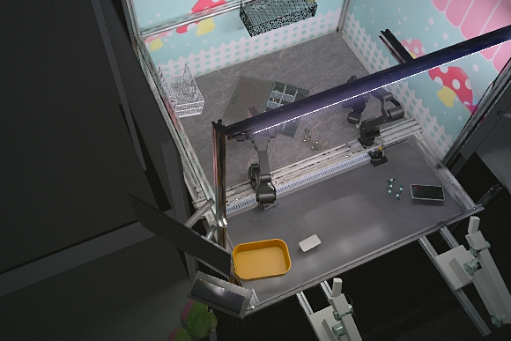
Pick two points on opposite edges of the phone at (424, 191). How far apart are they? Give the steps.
Real size ~ 15.3 cm
Opposite edges: (411, 191), (443, 193)
Size in the image = sqrt((443 - 411)**2 + (193 - 191)**2) = 32 px
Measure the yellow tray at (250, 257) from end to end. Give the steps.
Real size ~ 24.4 cm
Opposite edges: (234, 264), (289, 256)
Size in the image = sqrt((289 - 234)**2 + (264 - 256)**2) = 56 px
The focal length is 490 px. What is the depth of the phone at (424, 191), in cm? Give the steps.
Distance = focal length * real size / size in the image = 490 * 15.3 / 32 = 234.3 cm
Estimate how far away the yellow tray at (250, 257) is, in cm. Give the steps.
Distance = focal length * real size / size in the image = 490 * 24.4 / 56 = 213.5 cm
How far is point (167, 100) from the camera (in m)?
2.134
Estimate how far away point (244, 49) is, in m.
2.787
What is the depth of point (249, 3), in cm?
246.5
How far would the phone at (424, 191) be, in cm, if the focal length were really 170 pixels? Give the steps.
Distance = focal length * real size / size in the image = 170 * 15.3 / 32 = 81.3 cm
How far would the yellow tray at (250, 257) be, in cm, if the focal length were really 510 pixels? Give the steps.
Distance = focal length * real size / size in the image = 510 * 24.4 / 56 = 222.2 cm
